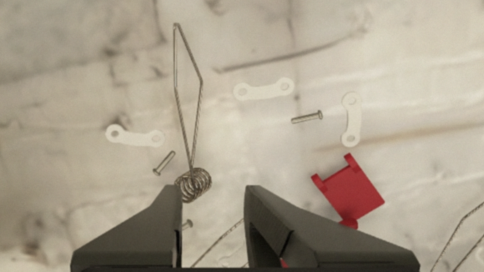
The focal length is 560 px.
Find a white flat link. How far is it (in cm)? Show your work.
Position in the image: (264, 90)
Edge pixels: (232, 93), (294, 85)
Size in pixels = √((294 − 232)² + (93 − 85)²) = 63 px
Real size ≈ 2.2 cm
Distance from the camera = focal length × real size / size in pixels = 560 × 2.2 / 63 = 19.6 cm
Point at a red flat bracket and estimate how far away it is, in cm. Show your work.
Position in the image: (350, 193)
Edge pixels: (330, 202), (367, 176)
Size in pixels = √((367 − 330)² + (202 − 176)²) = 45 px
Real size ≈ 1.7 cm
Distance from the camera = focal length × real size / size in pixels = 560 × 1.7 / 45 = 21.2 cm
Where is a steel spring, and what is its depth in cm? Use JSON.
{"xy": [191, 177], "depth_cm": 19.0}
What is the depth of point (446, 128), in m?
0.20
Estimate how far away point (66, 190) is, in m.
0.21
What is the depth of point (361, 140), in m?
0.21
